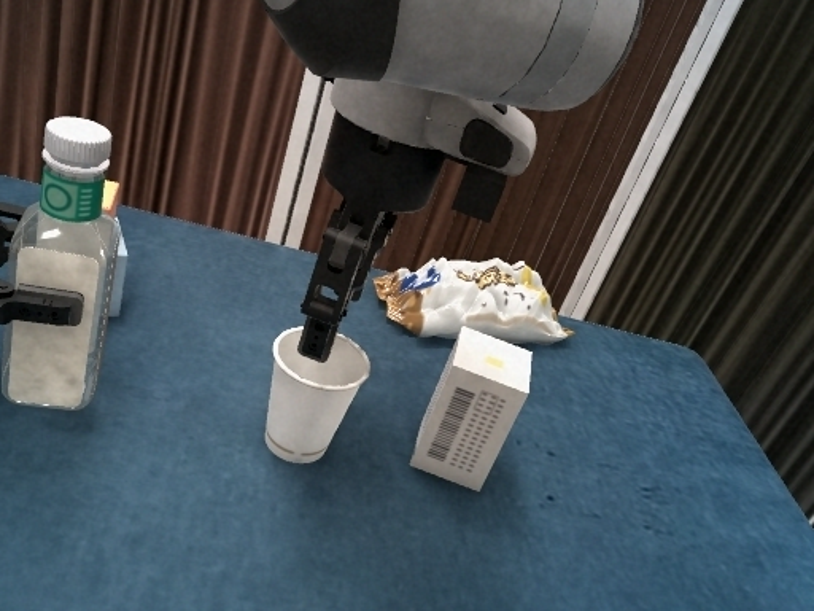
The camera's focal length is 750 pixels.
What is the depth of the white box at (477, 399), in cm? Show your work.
Physical size ≈ 12.5 cm
Opposite edges: (445, 478), (503, 340)
Size in the image = √((503 − 445)² + (478 − 340)²) = 150 px
Distance = focal length × physical size / size in the image = 750 × 12.5 / 150 = 62.5 cm
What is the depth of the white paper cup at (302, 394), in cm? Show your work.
Physical size ≈ 6.3 cm
Opposite edges: (270, 391), (352, 399)
Size in the image = √((352 − 270)² + (399 − 391)²) = 82 px
Distance = focal length × physical size / size in the image = 750 × 6.3 / 82 = 57.6 cm
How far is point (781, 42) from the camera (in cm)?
110.0
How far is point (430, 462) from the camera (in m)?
0.62
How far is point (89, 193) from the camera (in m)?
0.46
